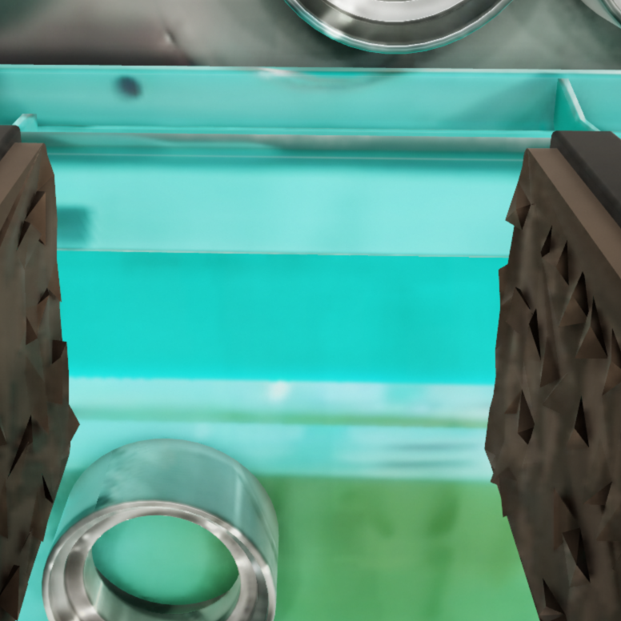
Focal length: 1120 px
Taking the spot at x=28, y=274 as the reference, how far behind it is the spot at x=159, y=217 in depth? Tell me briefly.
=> About 0.131 m further away.
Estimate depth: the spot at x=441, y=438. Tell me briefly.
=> About 0.365 m from the camera.
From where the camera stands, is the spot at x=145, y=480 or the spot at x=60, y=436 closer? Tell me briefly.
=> Going with the spot at x=60, y=436.
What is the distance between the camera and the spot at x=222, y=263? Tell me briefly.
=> The depth is 0.341 m.
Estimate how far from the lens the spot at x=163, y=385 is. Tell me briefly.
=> I'd estimate 0.357 m.
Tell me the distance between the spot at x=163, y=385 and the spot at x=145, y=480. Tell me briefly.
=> Just about 0.033 m.
